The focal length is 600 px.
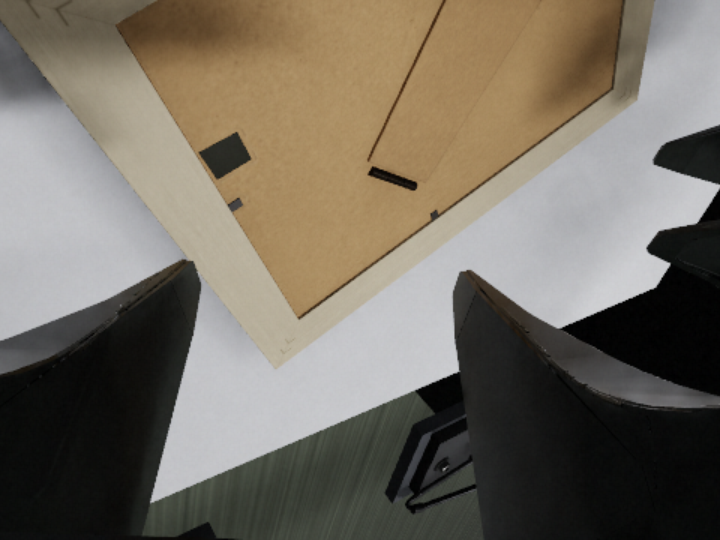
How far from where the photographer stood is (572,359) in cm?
9.1

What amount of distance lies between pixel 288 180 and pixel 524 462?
0.487 feet

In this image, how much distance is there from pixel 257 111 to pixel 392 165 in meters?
0.070

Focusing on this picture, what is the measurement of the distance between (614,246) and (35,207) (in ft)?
1.428

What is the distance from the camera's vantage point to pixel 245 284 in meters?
0.240

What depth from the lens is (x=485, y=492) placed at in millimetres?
123

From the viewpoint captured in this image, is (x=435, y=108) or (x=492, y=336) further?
(x=435, y=108)

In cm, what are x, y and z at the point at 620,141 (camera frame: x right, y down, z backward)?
(16.9, -8.3, -39.0)

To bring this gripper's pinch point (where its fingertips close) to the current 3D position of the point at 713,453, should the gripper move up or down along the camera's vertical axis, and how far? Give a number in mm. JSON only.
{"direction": "down", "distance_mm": 18}

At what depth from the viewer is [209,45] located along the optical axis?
173 mm

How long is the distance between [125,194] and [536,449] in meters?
0.164

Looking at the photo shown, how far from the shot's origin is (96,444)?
0.322 ft

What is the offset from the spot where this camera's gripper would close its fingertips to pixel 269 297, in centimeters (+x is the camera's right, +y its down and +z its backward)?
(-3.0, 1.4, -10.7)

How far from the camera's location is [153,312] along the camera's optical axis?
0.120 m

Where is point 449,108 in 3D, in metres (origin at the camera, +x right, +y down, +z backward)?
(0.037, -0.066, -0.247)

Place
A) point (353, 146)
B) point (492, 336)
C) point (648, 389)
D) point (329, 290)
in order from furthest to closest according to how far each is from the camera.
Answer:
1. point (329, 290)
2. point (353, 146)
3. point (492, 336)
4. point (648, 389)

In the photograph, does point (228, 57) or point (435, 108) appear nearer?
point (228, 57)

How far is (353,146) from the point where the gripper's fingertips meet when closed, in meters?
0.096

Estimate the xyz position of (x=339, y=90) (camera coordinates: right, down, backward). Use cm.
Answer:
(-0.7, -6.3, -21.0)

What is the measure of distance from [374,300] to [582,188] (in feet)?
0.557

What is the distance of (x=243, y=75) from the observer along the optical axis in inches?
7.30

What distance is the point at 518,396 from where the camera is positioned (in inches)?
4.04

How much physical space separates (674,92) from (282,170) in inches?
11.89

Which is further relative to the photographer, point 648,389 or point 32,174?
point 32,174

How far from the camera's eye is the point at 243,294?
9.56 inches

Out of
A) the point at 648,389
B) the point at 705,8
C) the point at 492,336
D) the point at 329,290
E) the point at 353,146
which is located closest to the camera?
the point at 648,389

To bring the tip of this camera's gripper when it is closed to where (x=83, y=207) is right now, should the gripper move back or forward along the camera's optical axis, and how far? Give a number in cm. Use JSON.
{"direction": "forward", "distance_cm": 5.4}
